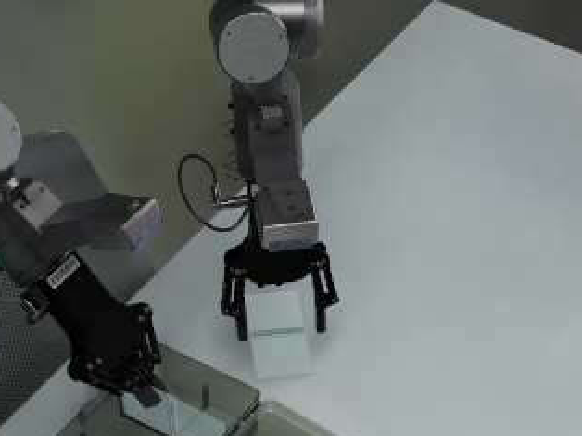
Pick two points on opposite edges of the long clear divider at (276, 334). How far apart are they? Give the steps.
Actual size ≈ 5.1 cm
Opposite edges: (250, 339), (305, 329)
Apparent size = √((305 - 250)² + (339 - 329)²) = 56 px
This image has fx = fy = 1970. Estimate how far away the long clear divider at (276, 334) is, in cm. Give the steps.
Depth = focal length × actual size / apparent size = 1970 × 5.1 / 56 = 179.4 cm
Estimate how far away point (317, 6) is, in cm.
160.2
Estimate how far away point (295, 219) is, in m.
1.55
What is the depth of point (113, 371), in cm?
163.3
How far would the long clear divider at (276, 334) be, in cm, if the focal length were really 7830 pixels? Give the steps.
Depth = focal length × actual size / apparent size = 7830 × 5.1 / 56 = 713.1 cm
